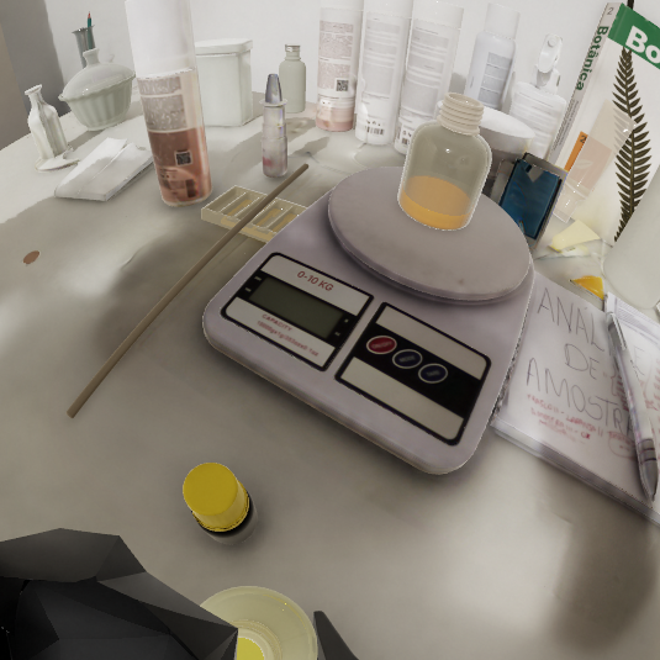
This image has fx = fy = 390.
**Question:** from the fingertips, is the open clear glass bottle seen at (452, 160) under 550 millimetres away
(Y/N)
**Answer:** Y

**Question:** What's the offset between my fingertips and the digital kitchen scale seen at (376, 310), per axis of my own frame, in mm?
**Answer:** right: 61 millimetres, up: 102 millimetres, forward: 115 millimetres

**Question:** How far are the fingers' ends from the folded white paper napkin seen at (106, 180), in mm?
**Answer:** about 397 millimetres

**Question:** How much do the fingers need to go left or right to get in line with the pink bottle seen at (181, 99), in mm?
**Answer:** left: 67 millimetres

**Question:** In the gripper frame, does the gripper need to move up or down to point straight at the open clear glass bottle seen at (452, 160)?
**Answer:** up

